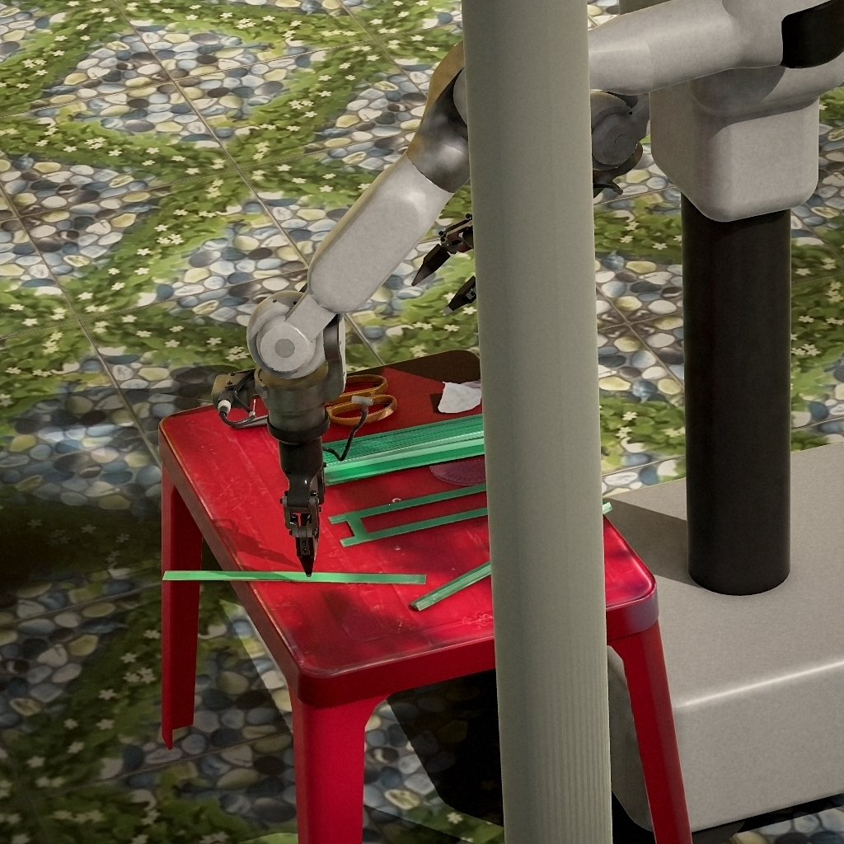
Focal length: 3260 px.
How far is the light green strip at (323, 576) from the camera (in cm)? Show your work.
Real size ≈ 30.4 cm
Endpoints: (164, 574), (425, 578)
Size in the image = √((425 − 164)² + (578 − 574)²) = 261 px
Depth = focal length × real size / size in the image = 3260 × 30.4 / 261 = 379.7 cm
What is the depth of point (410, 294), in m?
5.333
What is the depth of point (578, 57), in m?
2.232
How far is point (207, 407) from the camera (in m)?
4.092
